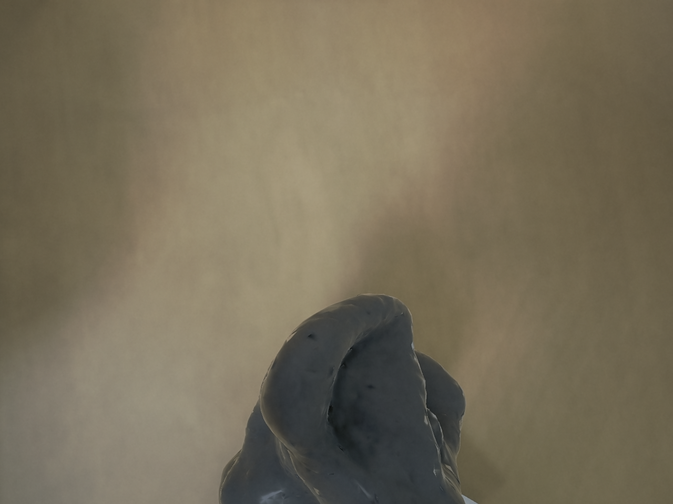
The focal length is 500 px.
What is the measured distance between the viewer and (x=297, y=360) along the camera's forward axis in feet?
0.352

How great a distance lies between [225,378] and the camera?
0.858 ft

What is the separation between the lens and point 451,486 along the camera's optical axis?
133 mm

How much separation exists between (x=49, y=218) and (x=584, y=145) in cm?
30.3

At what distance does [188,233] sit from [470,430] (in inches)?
7.37

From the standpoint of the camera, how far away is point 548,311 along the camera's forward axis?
0.951 ft

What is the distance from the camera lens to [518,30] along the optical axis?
0.995 feet

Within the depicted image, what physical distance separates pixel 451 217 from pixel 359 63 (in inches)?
4.02

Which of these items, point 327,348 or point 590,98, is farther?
point 590,98

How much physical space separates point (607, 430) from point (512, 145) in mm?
174

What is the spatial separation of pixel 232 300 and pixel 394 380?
15.1 cm

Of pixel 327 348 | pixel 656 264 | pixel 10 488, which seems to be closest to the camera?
pixel 327 348

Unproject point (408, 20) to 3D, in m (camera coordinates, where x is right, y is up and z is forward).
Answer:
(0.042, 0.135, 0.294)

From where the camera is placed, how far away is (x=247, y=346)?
0.265 metres

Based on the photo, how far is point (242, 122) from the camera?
0.901ft

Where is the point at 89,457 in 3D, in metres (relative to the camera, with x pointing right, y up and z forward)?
(-0.122, -0.102, 0.249)

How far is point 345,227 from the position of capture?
27.8 centimetres

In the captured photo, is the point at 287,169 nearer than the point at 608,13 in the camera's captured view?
Yes

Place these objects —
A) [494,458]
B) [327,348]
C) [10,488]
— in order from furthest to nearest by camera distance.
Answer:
[494,458]
[10,488]
[327,348]

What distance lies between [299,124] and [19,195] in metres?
0.149

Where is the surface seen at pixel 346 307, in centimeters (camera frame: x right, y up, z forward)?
(0.2, -1.3, 12.0)

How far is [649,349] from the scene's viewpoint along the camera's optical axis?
29.7cm
